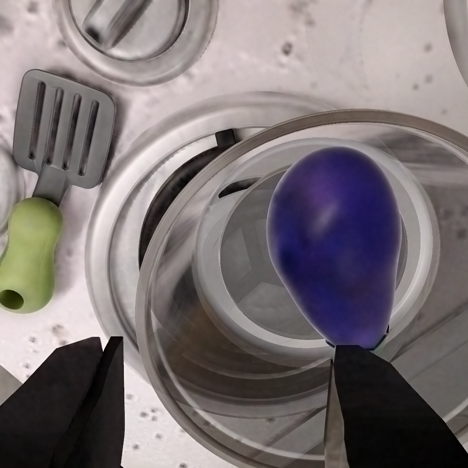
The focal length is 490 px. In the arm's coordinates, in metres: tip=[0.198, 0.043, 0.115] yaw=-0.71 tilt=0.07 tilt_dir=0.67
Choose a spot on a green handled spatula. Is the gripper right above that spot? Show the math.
Green handled spatula: pixel (39, 237)
Spot straight below the gripper: (224, 254)
Error right in the picture ~ -0.065 m
Error up in the picture ~ 0.005 m
Picture right, in the arm's axes = (cos(yaw), sin(yaw)) = (cos(-0.71), sin(-0.71)) = (0.758, -0.652)
Picture up, in the arm's axes = (-sin(yaw), cos(yaw)) = (0.652, 0.758)
Move = error right * picture right + error up * picture up = -0.065 * (0.758, -0.652) + 0.005 * (0.652, 0.758) = (-0.046, 0.046) m
Target = tip + move = (0.198, 0.043) + (-0.046, 0.046) = (0.152, 0.089) m
Distance to move = sqrt((-0.046)**2 + 0.046**2) = 0.065 m
Lined up (within 0.02 m)? 0.065 >= 0.02, so no
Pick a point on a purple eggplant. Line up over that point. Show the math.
Purple eggplant: pixel (354, 212)
Spot straight below the gripper: (224, 254)
Error right in the picture ~ 0.034 m
Error up in the picture ~ 0.027 m
Picture right, in the arm's axes = (cos(yaw), sin(yaw)) = (cos(-0.71), sin(-0.71)) = (0.758, -0.652)
Picture up, in the arm's axes = (-sin(yaw), cos(yaw)) = (0.652, 0.758)
Move = error right * picture right + error up * picture up = 0.034 * (0.758, -0.652) + 0.027 * (0.652, 0.758) = (0.043, -0.002) m
Target = tip + move = (0.198, 0.043) + (0.043, -0.002) = (0.241, 0.041) m
Distance to move = sqrt(0.043**2 + (-0.002)**2) = 0.043 m
Lined up before moving (within 0.02 m)? 0.043 >= 0.02, so no
